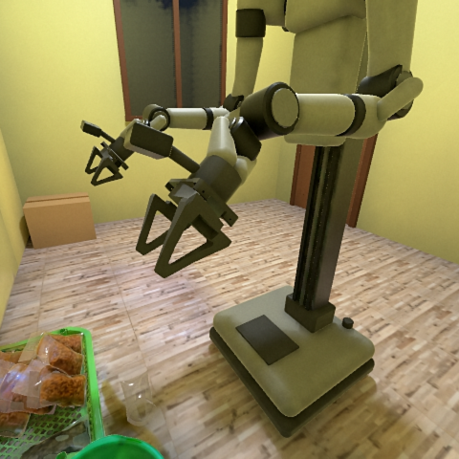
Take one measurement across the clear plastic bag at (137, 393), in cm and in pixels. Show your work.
Real size ≈ 17.3 cm
Edge pixels: (133, 377), (145, 424)
Size in pixels = √((145 − 133)² + (424 − 377)²) = 49 px
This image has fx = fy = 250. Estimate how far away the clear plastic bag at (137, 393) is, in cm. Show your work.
Depth = focal length × real size / size in pixels = 250 × 17.3 / 49 = 88.3 cm
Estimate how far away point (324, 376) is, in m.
0.827
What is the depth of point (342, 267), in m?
1.849
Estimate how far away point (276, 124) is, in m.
0.324
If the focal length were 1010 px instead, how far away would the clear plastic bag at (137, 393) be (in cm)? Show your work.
Depth = focal length × real size / size in pixels = 1010 × 17.3 / 49 = 356.6 cm
